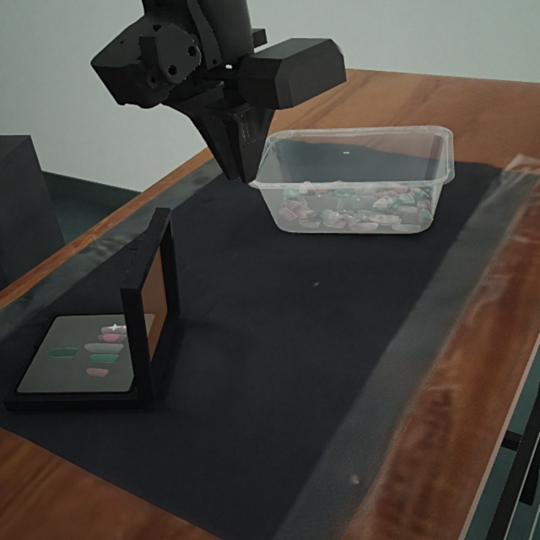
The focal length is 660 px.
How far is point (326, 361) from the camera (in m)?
0.437
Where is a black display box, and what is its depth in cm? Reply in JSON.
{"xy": [50, 387], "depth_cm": 42.6}
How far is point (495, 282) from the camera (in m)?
0.491
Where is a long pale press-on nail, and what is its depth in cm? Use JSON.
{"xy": [89, 348], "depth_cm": 45.3}
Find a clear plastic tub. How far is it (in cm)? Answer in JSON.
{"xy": [404, 157], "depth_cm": 60.5}
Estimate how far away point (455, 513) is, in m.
0.335
